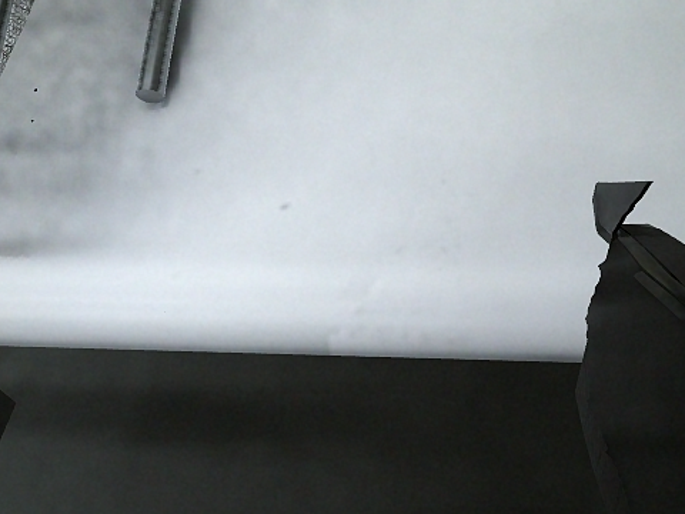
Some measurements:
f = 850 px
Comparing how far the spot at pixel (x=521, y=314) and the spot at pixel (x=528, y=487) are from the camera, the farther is the spot at pixel (x=528, y=487).
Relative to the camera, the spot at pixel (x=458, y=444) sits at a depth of 980 mm.
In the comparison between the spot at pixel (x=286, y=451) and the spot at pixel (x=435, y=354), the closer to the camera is the spot at pixel (x=435, y=354).
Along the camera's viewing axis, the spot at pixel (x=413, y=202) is 250 mm out.
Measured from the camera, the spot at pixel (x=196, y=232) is 255 mm away.
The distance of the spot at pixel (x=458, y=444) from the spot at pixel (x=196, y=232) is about 780 mm.
